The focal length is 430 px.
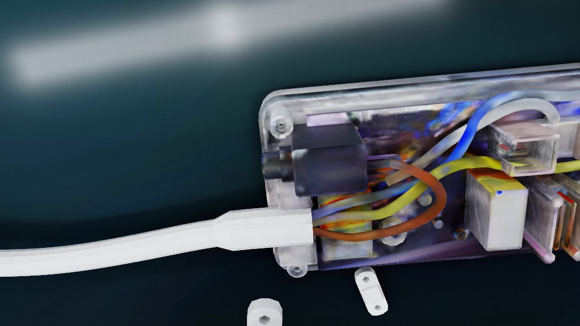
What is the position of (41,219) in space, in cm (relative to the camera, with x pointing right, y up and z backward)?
(-8.8, -2.0, -15.2)

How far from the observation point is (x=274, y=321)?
0.095 m

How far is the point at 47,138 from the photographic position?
0.463ft

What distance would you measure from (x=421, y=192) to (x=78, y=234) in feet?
0.391

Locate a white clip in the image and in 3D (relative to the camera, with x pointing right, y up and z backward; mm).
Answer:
[379,305], at (34, -54, -163)

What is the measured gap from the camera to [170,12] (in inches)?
5.01

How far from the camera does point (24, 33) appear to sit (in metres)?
0.129

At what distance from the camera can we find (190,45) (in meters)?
0.131

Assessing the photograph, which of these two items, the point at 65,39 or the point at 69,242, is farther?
the point at 69,242

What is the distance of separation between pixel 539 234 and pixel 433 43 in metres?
0.065

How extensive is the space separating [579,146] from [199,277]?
0.430ft

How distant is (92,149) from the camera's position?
0.468 feet

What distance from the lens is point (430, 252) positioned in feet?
0.460

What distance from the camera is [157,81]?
0.442ft

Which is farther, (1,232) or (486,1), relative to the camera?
(1,232)

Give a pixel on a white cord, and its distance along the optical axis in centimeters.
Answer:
[52, 261], 13.3 centimeters

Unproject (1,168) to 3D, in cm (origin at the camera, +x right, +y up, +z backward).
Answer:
(-9.7, -0.2, -14.5)
